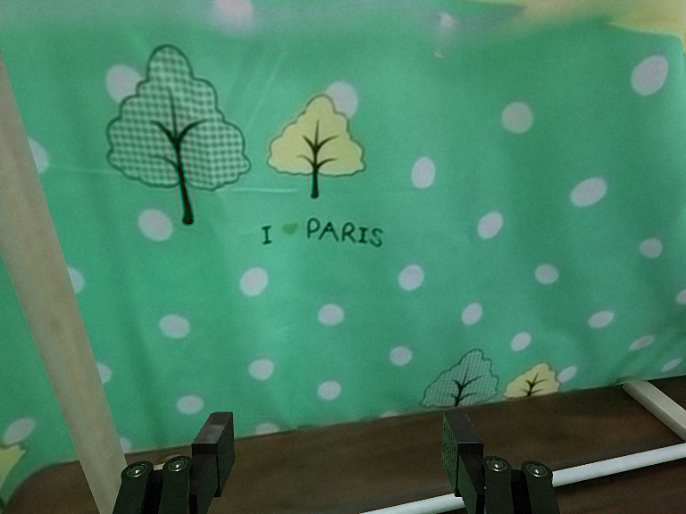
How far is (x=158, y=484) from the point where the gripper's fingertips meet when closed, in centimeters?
5.5

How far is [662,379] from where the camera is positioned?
1.844ft

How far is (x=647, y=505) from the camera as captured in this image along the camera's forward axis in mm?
398

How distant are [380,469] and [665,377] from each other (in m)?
0.445

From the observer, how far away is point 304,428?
1.544 feet

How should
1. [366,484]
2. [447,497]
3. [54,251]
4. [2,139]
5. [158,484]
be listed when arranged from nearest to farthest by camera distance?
1. [158,484]
2. [2,139]
3. [54,251]
4. [447,497]
5. [366,484]

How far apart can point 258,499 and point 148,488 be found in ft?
1.116

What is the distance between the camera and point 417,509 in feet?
1.189

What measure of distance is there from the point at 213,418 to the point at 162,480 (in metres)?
0.024

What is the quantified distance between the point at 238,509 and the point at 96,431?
213 mm

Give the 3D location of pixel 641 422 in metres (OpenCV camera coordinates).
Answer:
(0.370, 0.205, 0.492)

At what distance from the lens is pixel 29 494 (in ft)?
1.284

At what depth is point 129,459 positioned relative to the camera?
1.407ft

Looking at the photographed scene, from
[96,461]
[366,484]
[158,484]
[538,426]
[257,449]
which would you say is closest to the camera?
[158,484]

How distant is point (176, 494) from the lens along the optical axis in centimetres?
9.7

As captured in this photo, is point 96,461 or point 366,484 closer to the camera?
point 96,461

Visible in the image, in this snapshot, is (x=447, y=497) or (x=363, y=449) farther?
(x=363, y=449)

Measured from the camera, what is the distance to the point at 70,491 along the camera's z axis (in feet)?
1.298

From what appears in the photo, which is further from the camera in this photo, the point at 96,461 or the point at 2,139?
the point at 96,461

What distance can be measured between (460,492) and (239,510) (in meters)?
0.346

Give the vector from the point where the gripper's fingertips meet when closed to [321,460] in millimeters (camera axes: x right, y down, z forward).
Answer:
(-22, 161, 299)

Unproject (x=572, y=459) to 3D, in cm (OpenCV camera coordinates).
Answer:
(25.5, 22.5, 44.3)

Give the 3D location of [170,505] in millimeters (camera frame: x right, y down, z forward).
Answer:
(-41, 59, 94)

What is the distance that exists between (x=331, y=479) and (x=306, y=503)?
0.115 feet

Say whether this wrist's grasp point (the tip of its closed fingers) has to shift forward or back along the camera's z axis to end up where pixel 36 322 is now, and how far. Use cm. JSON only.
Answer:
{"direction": "forward", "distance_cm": 5.9}

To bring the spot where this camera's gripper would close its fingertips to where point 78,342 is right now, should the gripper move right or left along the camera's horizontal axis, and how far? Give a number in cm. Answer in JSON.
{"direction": "left", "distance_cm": 14.1}

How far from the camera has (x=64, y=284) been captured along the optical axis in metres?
0.204
